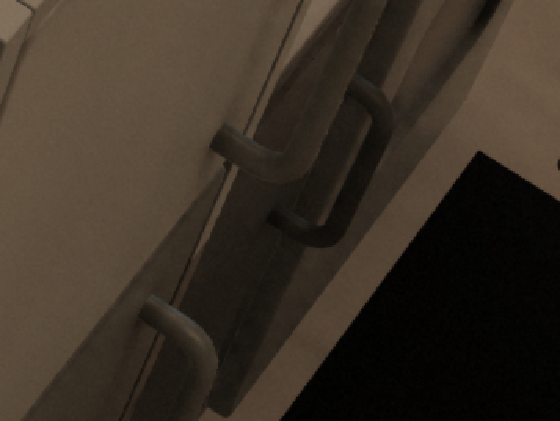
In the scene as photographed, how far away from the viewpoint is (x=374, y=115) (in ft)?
5.444

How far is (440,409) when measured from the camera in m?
2.016

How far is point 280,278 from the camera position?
71.56 inches

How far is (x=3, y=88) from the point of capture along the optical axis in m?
0.971

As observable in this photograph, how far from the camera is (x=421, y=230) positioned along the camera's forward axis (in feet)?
6.808

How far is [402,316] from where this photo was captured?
2.041m

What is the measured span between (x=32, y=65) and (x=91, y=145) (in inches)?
5.30

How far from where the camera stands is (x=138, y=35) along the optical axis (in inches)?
42.84

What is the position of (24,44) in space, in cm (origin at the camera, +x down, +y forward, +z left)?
(-3.7, 97.0, 5.7)

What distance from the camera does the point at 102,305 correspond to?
129.7 cm

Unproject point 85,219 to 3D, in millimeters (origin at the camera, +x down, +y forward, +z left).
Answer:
(2, 1177, 53)

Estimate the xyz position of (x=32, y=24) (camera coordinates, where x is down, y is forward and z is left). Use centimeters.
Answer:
(-4.1, 95.8, 5.5)

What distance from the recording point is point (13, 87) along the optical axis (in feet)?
3.216
